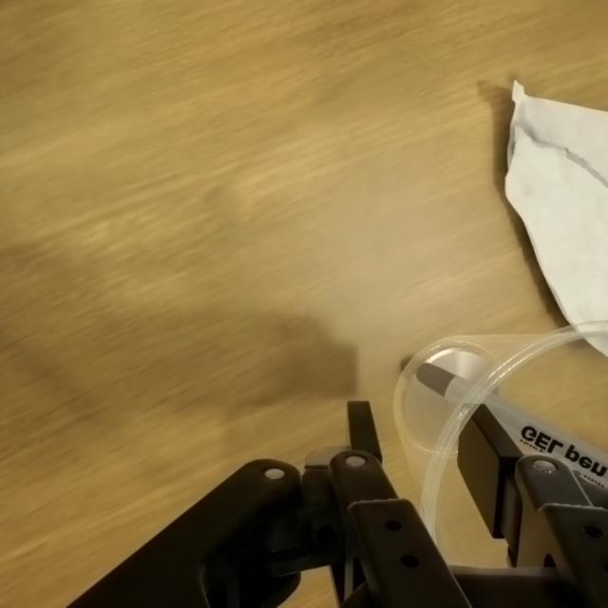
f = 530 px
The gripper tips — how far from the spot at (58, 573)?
14.4 centimeters
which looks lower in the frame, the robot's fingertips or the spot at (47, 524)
The spot at (47, 524)
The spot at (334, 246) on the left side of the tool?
Yes
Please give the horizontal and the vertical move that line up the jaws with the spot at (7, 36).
Left by 12.5 centimeters, up by 11.9 centimeters
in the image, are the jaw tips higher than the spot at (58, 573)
Yes
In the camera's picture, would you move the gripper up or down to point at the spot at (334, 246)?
Up
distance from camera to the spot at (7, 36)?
16.2 centimeters
